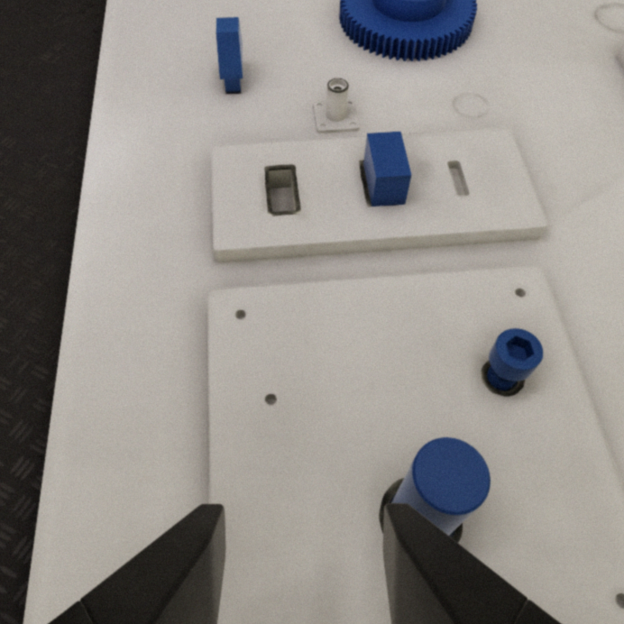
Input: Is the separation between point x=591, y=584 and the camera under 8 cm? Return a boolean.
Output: false
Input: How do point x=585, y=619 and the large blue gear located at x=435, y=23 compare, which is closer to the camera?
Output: Point x=585, y=619 is in front.
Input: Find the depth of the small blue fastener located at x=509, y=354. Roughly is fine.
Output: It's about 17 cm away.
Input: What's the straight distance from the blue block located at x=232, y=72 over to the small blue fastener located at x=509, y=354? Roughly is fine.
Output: It comes to 16 cm.
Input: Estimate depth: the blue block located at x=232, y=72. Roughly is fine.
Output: About 25 cm.
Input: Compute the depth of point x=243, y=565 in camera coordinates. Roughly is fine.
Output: Depth: 15 cm.
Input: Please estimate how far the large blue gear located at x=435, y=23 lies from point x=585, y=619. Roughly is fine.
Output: Just about 23 cm.
